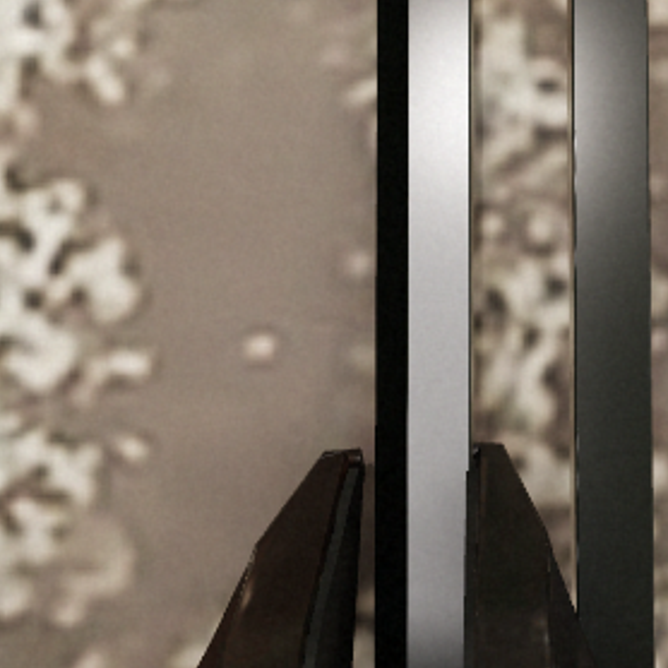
| the spot at (385, 87) distance from lens | 116 millimeters. |
| the dark moulding strip seen at (433, 222) distance from lens | 109 millimeters. |
| the spot at (606, 388) distance from lens | 111 millimeters. |
| the spot at (448, 332) distance from lens | 109 millimeters. |
